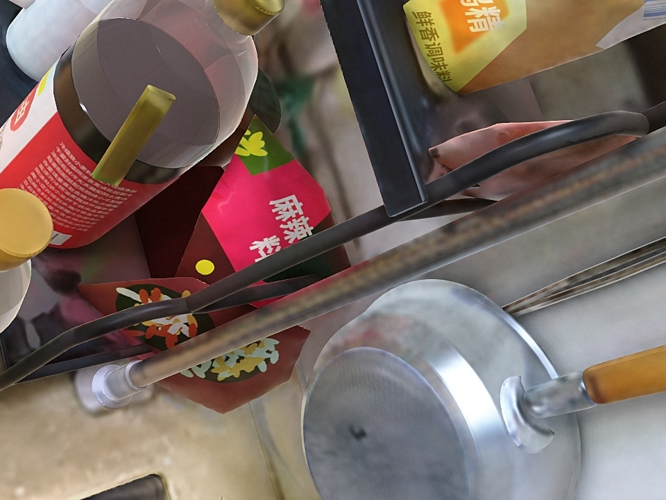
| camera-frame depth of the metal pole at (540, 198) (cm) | 34.3 |
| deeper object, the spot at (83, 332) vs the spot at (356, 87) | spot at (83, 332) |
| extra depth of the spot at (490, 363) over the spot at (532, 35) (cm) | 11.2 |
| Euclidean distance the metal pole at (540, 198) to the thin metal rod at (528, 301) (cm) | 17.0 |
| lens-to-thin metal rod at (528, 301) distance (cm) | 50.0 |
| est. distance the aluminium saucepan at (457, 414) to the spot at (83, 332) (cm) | 22.7 |
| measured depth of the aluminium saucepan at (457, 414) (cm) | 45.9 |
